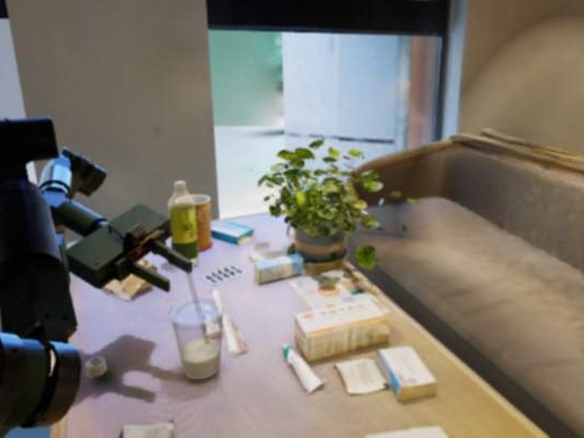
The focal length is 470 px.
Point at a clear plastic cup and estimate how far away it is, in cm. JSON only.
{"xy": [201, 351], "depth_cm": 74.5}
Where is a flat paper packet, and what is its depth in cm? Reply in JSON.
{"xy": [368, 372], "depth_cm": 77.7}
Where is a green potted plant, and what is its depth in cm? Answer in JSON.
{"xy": [321, 224], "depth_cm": 114.1}
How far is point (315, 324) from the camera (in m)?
0.828
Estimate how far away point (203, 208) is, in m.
1.208
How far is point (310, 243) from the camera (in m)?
1.126
